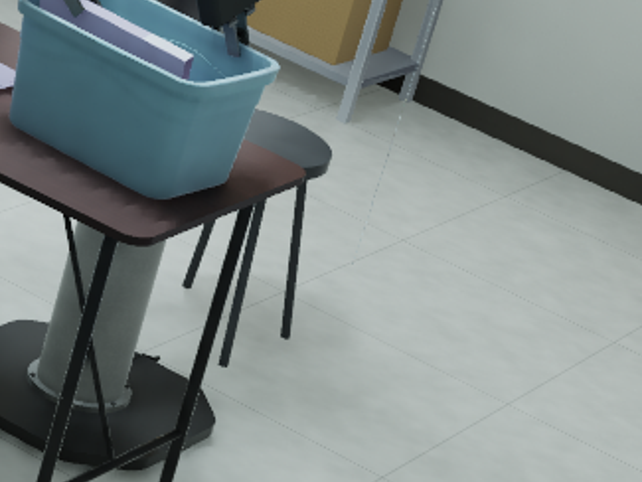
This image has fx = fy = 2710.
Q: How far back from the lens is the light blue plastic bin seen at (109, 101)?
[a] 2.93 m [b] 4.47 m
A: b
Q: distance camera the spot at (313, 423)
[a] 9.09 m [b] 2.16 m [c] 5.63 m [d] 3.49 m
A: c
Q: As seen in the photo, which lies farther from the camera: the spot at (109, 340) or the spot at (54, 95)?
[a] the spot at (54, 95) [b] the spot at (109, 340)
A: b
Q: The light blue plastic bin seen at (109, 101) from the spot at (109, 340), distance?
[a] 1.82 m [b] 0.91 m [c] 0.46 m
A: b
Q: Tell me how far into the scene the spot at (226, 180) sits, measured from the camera.
[a] 4.64 m [b] 10.13 m [c] 2.12 m
A: a
Q: I want to know how far the spot at (115, 198) is from the camera.
[a] 9.45 m [b] 0.99 m [c] 4.45 m [d] 2.10 m
A: c
Q: Can you estimate how far the spot at (313, 423) is from the spot at (115, 198)?
[a] 0.82 m [b] 1.31 m
A: b
Q: Where along the depth axis is the spot at (89, 253), counting from the camera?
[a] 5.22 m [b] 2.49 m [c] 10.95 m [d] 22.97 m
A: a
